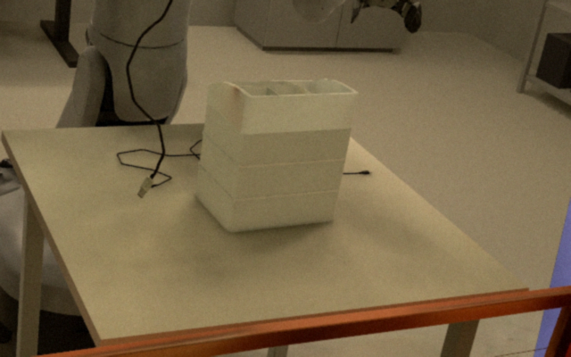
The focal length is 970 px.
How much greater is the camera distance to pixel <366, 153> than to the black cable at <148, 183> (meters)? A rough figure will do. Looks like 0.6 meters.
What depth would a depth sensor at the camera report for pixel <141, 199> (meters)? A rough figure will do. Approximately 1.8 meters.
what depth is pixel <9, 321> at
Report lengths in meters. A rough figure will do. Its depth is about 2.4 meters.
